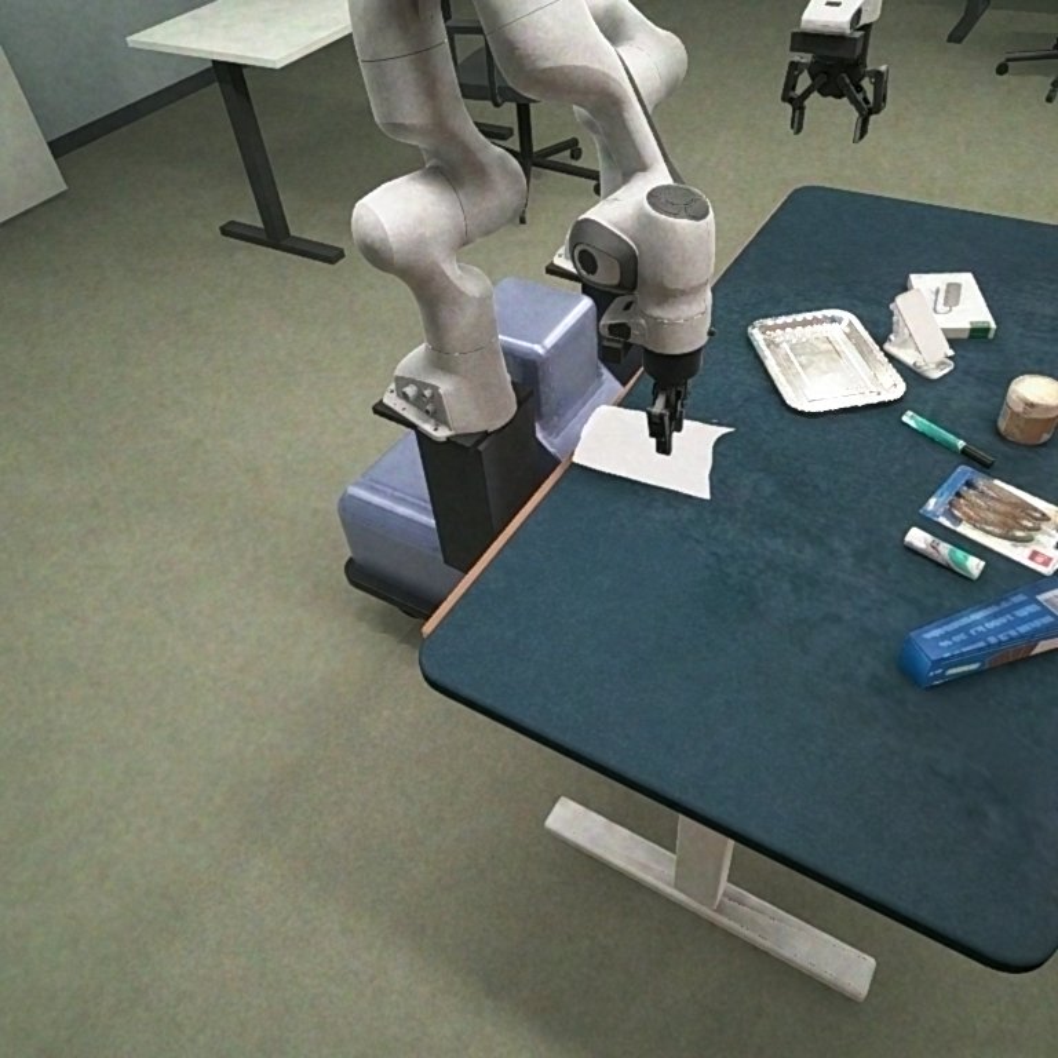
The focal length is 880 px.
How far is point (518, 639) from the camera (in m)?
1.084
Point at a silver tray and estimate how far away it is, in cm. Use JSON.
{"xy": [838, 365], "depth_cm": 141.8}
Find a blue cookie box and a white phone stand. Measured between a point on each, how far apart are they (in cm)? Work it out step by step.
Blue cookie box: at (1036, 608), depth ≈ 99.4 cm
White phone stand: at (920, 350), depth ≈ 136.4 cm
Offset across the image ≈ 37.0 cm
Depth offset = 136.4 - 99.4 = 37.0 cm
Distance = sqrt(offset across the image^2 + depth offset^2) = sqrt(37.0^2 + 37.0^2) = 52.3 cm
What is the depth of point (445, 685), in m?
1.047
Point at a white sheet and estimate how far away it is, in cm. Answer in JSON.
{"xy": [631, 444], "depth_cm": 131.5}
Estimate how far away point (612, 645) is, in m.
1.066
